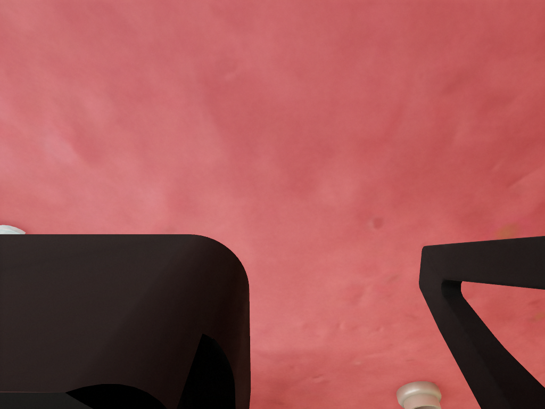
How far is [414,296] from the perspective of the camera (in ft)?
0.800

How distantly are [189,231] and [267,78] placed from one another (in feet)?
0.337

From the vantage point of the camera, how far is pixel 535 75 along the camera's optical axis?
15.7cm

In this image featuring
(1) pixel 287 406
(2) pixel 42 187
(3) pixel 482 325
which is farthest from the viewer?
(1) pixel 287 406

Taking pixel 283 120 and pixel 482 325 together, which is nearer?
pixel 482 325

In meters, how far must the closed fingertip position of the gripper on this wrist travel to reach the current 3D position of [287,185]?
0.083

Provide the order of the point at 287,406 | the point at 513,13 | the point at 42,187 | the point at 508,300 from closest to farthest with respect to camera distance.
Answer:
the point at 513,13 < the point at 42,187 < the point at 508,300 < the point at 287,406

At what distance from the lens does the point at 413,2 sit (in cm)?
14.0

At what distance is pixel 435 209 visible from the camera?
0.657 feet

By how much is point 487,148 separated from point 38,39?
0.216 meters

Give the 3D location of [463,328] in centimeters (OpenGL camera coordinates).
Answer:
(5.0, -3.2, -9.1)

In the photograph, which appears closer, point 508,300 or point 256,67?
point 256,67

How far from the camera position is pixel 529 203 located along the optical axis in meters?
0.197

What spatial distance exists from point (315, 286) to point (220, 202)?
9.2 cm

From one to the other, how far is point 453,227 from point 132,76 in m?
0.192

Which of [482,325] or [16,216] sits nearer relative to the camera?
[482,325]

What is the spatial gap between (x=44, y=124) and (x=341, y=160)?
150 mm

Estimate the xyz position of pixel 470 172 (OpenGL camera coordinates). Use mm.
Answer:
(106, 17, -186)

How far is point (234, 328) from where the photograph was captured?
0.026 metres

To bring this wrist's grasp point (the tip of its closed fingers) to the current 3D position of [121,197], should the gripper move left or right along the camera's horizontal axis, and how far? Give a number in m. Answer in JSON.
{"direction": "left", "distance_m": 0.084}

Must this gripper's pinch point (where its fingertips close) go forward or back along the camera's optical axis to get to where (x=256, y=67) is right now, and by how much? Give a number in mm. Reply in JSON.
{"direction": "forward", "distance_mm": 40}

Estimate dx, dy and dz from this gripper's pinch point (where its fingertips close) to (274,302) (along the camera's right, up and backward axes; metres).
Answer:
(0.002, -0.049, -0.133)

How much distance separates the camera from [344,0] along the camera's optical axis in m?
0.140

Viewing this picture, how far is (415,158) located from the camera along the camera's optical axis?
181mm

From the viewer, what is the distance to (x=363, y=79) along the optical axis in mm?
158

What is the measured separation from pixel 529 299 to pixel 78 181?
0.302 m

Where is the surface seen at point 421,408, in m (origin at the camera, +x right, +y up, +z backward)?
(0.137, -0.187, -0.319)
